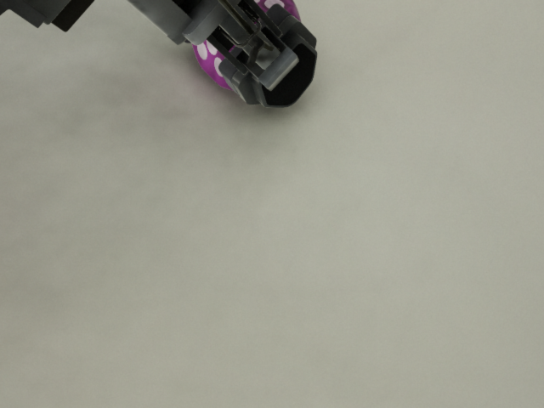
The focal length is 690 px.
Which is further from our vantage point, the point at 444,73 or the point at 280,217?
the point at 444,73

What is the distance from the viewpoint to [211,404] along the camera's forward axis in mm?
210

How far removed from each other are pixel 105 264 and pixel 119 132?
0.070 m

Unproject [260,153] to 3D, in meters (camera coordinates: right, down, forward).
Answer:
(-0.005, -0.021, 0.290)

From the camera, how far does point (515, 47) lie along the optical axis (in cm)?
36.9

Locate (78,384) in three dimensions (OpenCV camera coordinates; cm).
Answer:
(-5.8, 5.4, 21.0)

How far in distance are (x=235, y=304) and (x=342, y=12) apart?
0.662ft

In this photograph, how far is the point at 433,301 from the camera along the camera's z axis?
246 mm

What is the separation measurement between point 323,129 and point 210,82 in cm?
5.8

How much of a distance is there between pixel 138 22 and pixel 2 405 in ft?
0.678

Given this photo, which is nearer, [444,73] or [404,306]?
[404,306]

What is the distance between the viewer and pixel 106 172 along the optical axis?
273mm

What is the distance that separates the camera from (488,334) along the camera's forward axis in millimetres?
239

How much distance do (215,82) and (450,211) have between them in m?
0.121

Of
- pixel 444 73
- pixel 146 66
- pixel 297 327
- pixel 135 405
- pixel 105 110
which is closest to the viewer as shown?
pixel 135 405

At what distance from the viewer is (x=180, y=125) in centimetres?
29.6

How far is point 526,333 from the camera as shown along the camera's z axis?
24.1 cm

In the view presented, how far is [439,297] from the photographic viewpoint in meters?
0.247

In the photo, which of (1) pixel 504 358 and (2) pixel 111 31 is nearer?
(1) pixel 504 358

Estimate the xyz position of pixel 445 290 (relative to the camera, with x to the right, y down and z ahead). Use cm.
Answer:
(6.3, 3.1, 25.0)

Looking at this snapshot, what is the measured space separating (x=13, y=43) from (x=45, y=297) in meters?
0.147

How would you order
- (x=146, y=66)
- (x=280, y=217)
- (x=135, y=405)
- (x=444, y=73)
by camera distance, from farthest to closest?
1. (x=444, y=73)
2. (x=146, y=66)
3. (x=280, y=217)
4. (x=135, y=405)

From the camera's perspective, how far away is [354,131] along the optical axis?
306 mm
